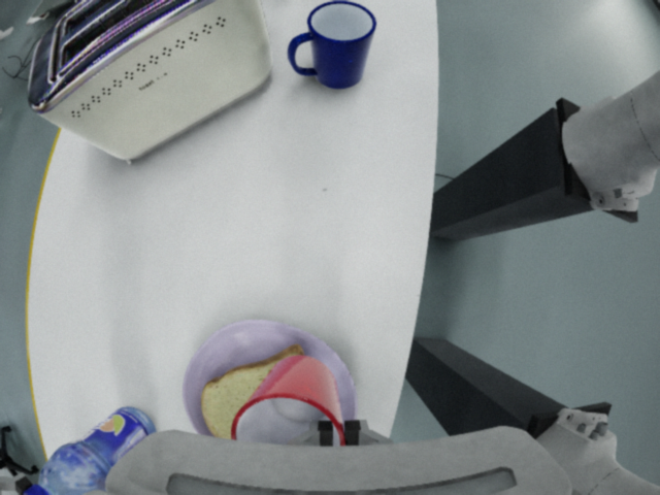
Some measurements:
* **pixel (x=380, y=382) z distance from camera:** 323 millimeters
* **closer: the blue mug located at (x=347, y=24) or pixel (x=391, y=453):** pixel (x=391, y=453)
* **pixel (x=442, y=180) depth:** 1024 millimeters
* **depth of pixel (x=114, y=397):** 313 millimeters
* **distance from camera to pixel (x=154, y=48):** 183 millimeters
* **pixel (x=529, y=88) range from camera:** 1071 millimeters
* **depth of pixel (x=216, y=157):** 339 millimeters
